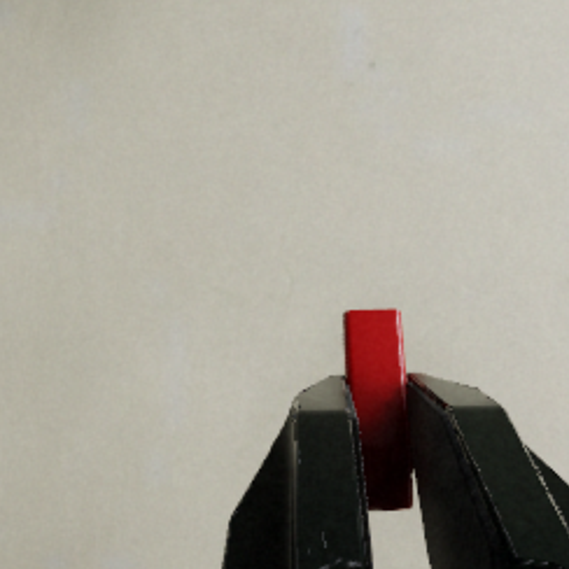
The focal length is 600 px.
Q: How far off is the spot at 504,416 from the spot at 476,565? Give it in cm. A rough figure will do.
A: around 2 centimeters
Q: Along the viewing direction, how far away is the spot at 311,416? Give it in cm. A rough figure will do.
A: around 8 centimeters
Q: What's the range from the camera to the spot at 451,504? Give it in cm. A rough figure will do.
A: around 7 centimeters
